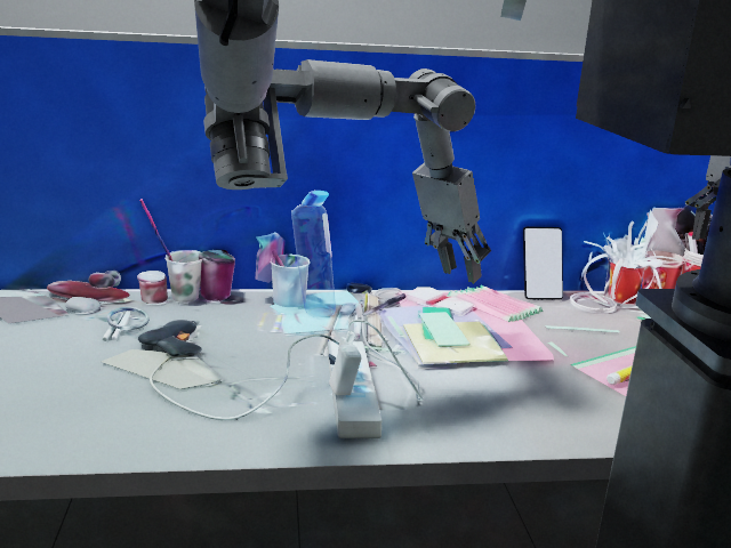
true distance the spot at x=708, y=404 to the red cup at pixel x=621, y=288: 0.88 m
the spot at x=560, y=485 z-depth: 2.09 m
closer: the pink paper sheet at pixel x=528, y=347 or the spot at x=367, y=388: the spot at x=367, y=388
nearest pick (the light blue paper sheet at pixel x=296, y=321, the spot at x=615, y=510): the spot at x=615, y=510
